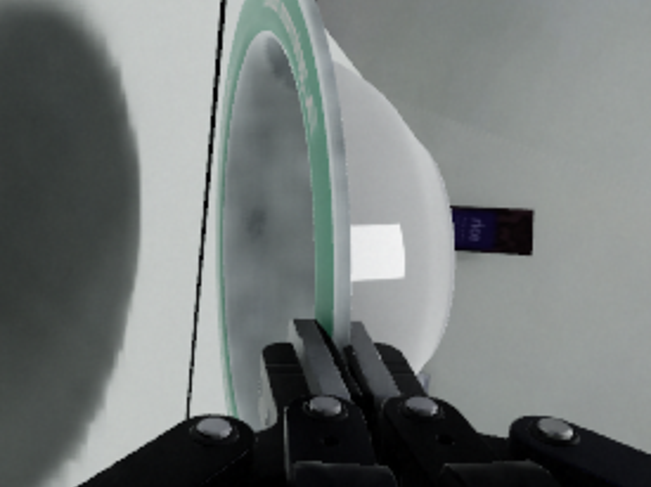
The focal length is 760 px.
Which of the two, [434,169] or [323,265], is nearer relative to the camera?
[323,265]

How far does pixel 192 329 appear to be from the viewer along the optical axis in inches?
15.22

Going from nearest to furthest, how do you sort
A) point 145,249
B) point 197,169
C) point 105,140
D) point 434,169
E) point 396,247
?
point 396,247 → point 434,169 → point 105,140 → point 145,249 → point 197,169

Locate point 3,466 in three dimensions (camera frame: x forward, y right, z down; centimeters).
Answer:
(22.7, -10.0, 7.0)

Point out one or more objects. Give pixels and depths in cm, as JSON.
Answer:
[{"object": "dark package", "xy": [503, 237], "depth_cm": 173.1}, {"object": "white bowl", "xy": [297, 247], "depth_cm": 28.2}]

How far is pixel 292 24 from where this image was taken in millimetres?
178

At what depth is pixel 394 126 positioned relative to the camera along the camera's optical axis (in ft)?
0.638

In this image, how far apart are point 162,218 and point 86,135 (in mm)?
80

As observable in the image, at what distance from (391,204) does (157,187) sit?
0.169 meters

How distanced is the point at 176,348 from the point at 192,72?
13.3cm

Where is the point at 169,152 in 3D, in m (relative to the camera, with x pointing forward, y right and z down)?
(0.333, -0.069, -0.040)

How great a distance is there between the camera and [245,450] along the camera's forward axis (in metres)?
0.108

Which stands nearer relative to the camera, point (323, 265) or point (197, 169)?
point (323, 265)

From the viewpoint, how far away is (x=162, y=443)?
0.352 ft

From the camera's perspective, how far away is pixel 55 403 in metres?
0.255

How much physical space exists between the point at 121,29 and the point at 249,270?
0.335 feet

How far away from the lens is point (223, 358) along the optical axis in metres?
0.284

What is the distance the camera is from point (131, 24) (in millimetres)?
283
